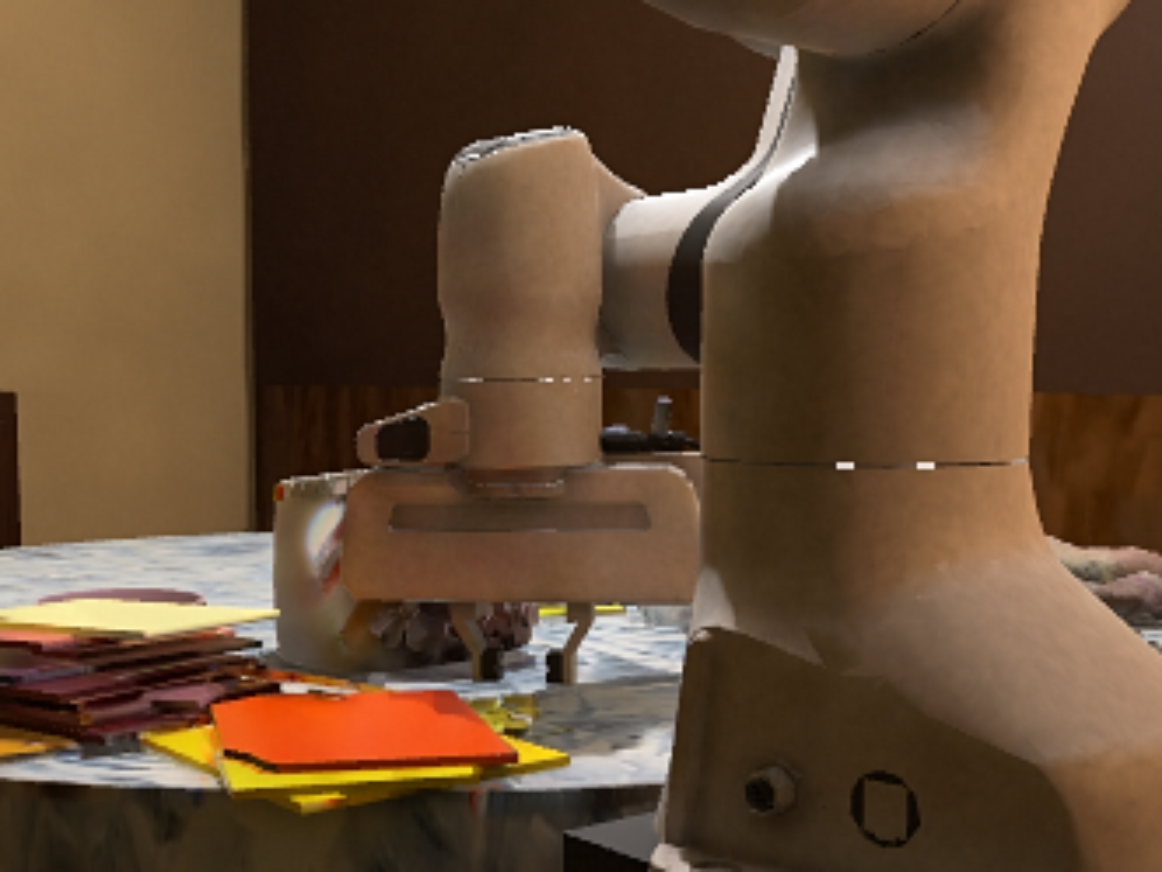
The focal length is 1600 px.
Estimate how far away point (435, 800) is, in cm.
70.6
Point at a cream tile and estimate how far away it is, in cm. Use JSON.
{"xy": [54, 618], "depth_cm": 88.7}
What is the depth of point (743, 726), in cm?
52.5
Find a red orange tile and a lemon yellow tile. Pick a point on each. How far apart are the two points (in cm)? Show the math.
Red orange tile: pixel (267, 733), depth ≈ 75.4 cm
Lemon yellow tile: pixel (316, 782), depth ≈ 68.2 cm
Difference in the image plane ≈ 2.9 cm
Depth difference = 75.4 - 68.2 = 7.2 cm
Straight-line distance = √(difference in the image plane² + depth difference²) = √(2.9² + 7.2²) = 7.8 cm
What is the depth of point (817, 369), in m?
0.51
